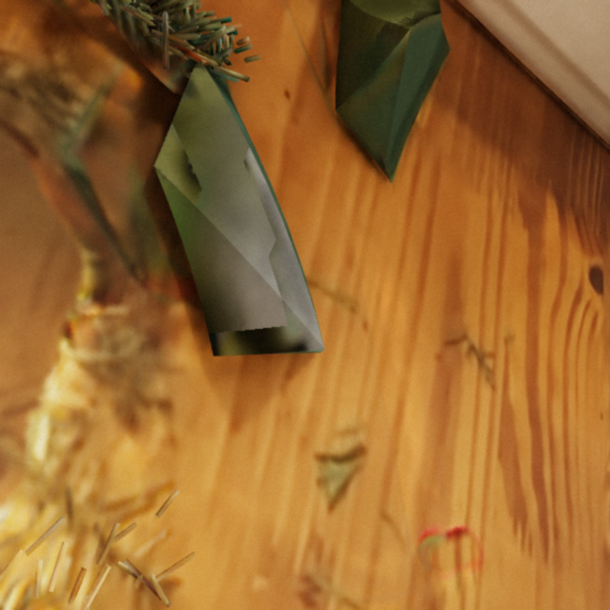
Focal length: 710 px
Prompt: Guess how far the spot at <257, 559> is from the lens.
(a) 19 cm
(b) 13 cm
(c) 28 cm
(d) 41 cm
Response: a

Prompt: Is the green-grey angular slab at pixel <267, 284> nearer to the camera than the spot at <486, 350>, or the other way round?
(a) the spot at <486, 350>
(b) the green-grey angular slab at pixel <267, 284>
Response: b

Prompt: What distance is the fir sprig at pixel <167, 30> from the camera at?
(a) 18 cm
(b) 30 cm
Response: a

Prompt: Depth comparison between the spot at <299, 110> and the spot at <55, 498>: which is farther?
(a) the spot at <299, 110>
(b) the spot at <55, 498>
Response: a

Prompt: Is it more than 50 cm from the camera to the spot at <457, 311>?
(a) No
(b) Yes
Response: a

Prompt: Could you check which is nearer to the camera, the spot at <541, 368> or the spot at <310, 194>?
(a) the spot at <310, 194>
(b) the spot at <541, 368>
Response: a

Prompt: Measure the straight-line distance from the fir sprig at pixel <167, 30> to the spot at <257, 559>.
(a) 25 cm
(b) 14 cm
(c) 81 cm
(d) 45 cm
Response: b

